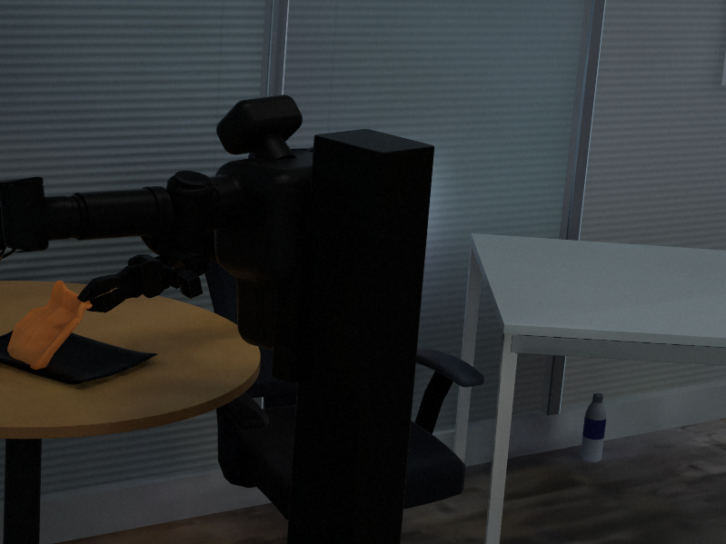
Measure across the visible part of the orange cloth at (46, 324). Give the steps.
Physical size ≈ 17.9 cm
Opposite edges: (19, 360), (72, 291)
Size in pixels = √((72 - 19)² + (360 - 291)²) = 87 px
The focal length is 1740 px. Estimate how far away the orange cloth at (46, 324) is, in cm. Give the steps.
Depth = focal length · physical size / size in pixels = 1740 · 17.9 / 87 = 358.0 cm
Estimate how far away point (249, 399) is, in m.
3.99
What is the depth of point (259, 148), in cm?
335.6
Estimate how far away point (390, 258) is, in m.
3.17
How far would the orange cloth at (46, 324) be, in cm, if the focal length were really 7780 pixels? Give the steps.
Depth = focal length · physical size / size in pixels = 7780 · 17.9 / 87 = 1600.7 cm
